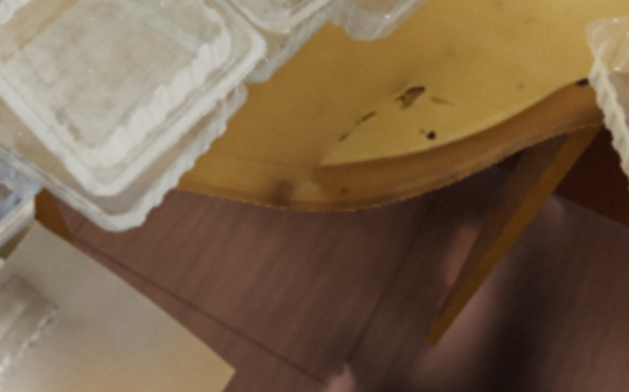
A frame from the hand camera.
- what is distance of the nested clear containers at column 94, row 49 to the camera
Round it.
- 0.33 m
- camera to point column 92, row 275 distance pls
Round it.
- 0.39 m
- Say the depth of point column 136, row 340. Round it.
- 0.40 m
- Along the viewing direction, how far away is point column 55, row 253? Round it.
- 0.39 m
- Point column 564, row 157 — depth? Round it.
- 0.67 m
- Along the viewing direction, how far away is point column 175, row 377? Round it.
- 0.41 m
